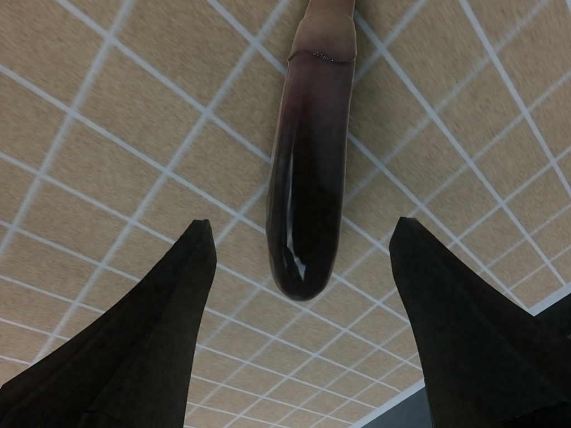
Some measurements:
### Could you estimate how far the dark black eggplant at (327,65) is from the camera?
About 106 mm.

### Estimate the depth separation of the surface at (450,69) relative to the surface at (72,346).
About 82 mm.

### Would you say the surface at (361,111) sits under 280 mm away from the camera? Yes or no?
Yes.

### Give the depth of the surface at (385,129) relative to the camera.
About 152 mm.

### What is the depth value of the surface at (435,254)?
About 87 mm.

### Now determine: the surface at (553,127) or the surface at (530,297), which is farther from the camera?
The surface at (530,297).

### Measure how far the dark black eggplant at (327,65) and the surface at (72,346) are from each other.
About 118 mm.

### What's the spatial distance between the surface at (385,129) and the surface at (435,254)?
About 90 mm.

